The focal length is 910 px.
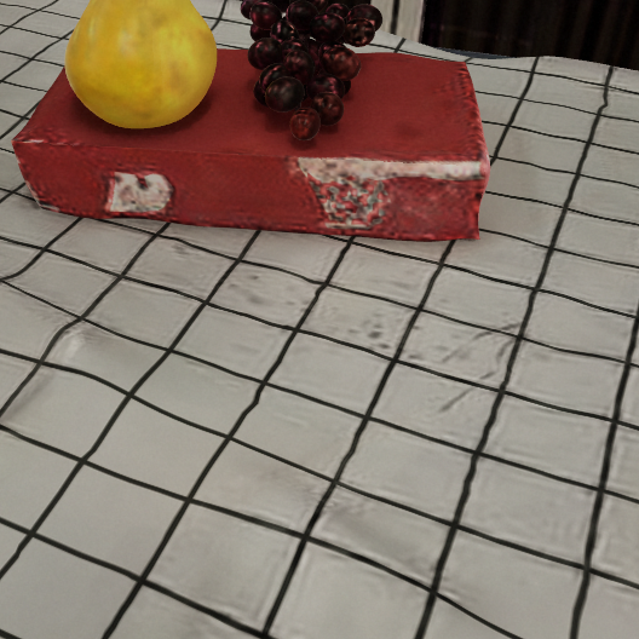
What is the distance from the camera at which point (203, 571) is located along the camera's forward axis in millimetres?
324

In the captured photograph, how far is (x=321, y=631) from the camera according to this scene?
30.9 centimetres

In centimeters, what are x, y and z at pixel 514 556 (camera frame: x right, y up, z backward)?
(6.9, -8.5, -34.1)

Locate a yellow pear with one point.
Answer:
(126,39)

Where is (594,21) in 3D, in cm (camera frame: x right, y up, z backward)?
(25.0, 27.4, -86.6)

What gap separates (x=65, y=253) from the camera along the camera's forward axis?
1.508 ft

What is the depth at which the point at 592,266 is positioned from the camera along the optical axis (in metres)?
0.477

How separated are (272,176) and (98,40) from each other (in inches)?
4.31

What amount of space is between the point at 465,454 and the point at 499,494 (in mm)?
23

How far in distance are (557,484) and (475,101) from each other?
0.227 m

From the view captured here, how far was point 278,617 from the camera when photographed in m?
0.314

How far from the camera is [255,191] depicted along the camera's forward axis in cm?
47.0

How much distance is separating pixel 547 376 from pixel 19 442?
0.229 meters

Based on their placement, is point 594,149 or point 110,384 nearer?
point 110,384

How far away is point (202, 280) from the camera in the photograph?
452 mm

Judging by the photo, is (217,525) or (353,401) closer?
(217,525)

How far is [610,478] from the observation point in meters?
0.368

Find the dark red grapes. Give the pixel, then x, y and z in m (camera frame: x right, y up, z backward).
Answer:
(277, 49), at (-0.022, 0.143, -0.476)
